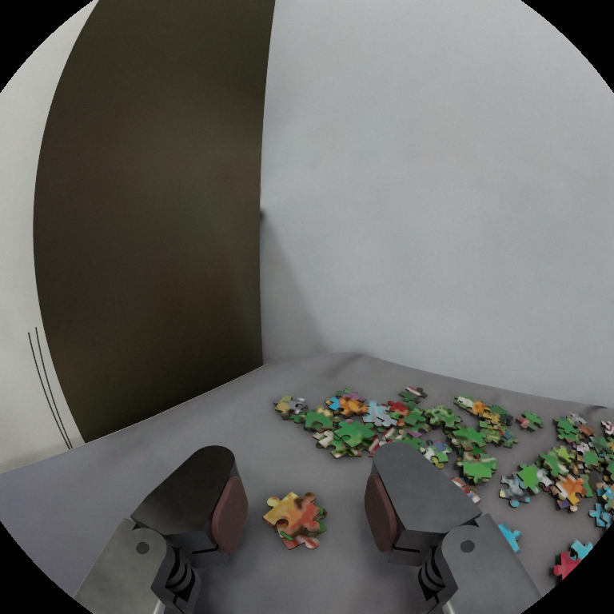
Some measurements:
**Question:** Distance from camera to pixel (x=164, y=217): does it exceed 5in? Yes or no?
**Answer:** Yes

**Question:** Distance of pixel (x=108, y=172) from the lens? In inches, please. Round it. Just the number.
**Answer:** 9

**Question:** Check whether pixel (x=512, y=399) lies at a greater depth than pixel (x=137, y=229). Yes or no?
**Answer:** No

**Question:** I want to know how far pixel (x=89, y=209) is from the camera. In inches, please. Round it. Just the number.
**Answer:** 9

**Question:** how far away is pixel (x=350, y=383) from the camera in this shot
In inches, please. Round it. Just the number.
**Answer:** 12

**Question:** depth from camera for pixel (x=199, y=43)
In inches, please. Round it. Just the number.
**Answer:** 10

